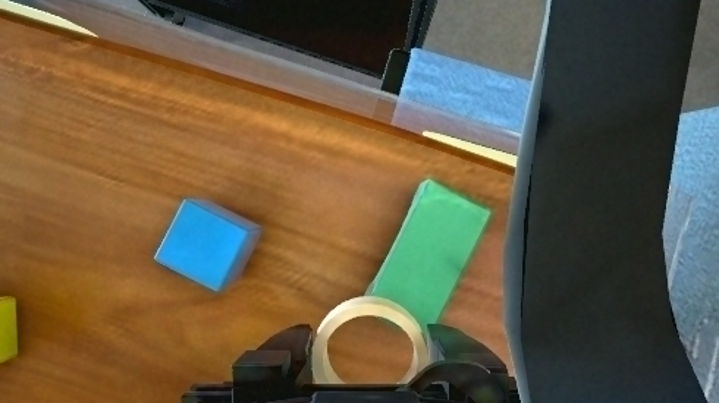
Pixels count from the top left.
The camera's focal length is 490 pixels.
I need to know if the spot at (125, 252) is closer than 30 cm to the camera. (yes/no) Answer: Yes
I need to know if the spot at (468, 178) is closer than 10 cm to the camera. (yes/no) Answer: No
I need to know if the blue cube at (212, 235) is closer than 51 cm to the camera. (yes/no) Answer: Yes
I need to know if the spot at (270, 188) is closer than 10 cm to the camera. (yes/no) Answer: No
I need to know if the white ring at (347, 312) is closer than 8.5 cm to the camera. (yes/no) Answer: No
